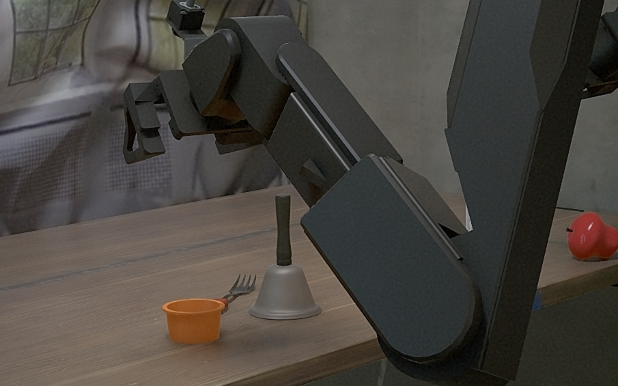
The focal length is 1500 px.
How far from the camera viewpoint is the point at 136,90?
4.397ft

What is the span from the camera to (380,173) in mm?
1129

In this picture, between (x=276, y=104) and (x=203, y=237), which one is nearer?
(x=276, y=104)

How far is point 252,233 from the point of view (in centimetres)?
202.2

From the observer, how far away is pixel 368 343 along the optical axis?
146.4 cm

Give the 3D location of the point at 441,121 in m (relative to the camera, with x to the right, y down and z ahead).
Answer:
(0.205, -0.111, 2.323)

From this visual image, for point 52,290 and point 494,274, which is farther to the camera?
point 52,290

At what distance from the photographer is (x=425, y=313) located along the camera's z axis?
3.549 feet

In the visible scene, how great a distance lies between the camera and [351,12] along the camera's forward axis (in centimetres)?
242.5

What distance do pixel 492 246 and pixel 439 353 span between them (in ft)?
0.288

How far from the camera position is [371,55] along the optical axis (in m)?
2.406

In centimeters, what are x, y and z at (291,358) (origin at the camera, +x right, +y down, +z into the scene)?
(-1.7, 15.4, 140.1)

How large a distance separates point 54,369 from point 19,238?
673mm

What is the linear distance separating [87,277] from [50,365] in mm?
386

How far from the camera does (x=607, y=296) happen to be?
2.151 meters

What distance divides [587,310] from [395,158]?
3.487ft

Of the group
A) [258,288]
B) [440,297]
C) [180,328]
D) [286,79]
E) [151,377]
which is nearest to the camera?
[440,297]
